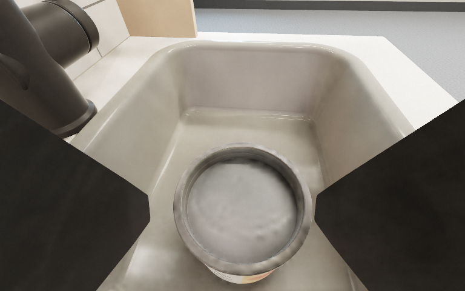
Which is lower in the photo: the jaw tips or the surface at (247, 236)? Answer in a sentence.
In the photo, the surface at (247, 236) appears lower than the jaw tips.

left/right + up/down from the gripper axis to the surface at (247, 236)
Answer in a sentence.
In gripper coordinates, pointing the fingers straight at the surface at (247, 236) calls for a shift of 0.3 in right and 0.7 in down.

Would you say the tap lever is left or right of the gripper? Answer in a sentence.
The tap lever is positioned to the gripper's left.

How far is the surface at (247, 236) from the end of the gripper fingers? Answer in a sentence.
The surface at (247, 236) is located 0.8 in from the end effector's fingertips.

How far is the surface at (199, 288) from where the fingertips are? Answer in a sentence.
The distance from the fingertips to the surface at (199, 288) is 2.7 in.

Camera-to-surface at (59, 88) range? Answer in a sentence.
In this image, the depth of the surface at (59, 88) is roughly 3.7 in.

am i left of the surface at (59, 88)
no

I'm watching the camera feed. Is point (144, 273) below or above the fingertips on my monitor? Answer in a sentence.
In the image, point (144, 273) is below the fingertips.

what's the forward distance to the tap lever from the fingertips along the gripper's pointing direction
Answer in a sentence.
Depth-wise, along the approach, the tap lever lies in front of the fingers by 2.0 in.

